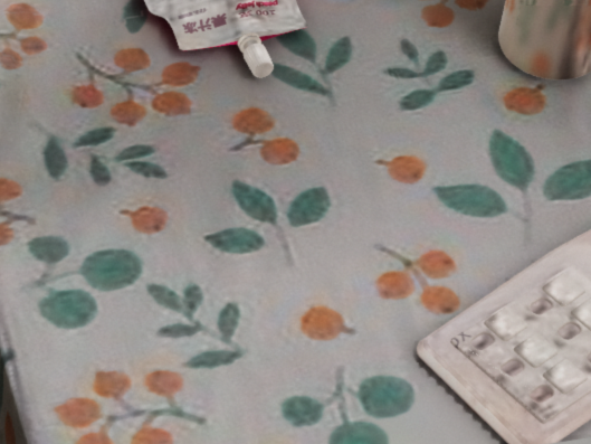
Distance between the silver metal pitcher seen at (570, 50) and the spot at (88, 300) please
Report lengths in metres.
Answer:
0.35
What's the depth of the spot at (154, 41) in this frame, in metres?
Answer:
1.82
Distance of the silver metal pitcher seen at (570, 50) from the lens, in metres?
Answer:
1.79
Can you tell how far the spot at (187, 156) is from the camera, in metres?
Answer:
1.75
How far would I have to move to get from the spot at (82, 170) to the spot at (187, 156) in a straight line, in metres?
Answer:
0.07
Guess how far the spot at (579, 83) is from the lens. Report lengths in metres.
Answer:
1.82
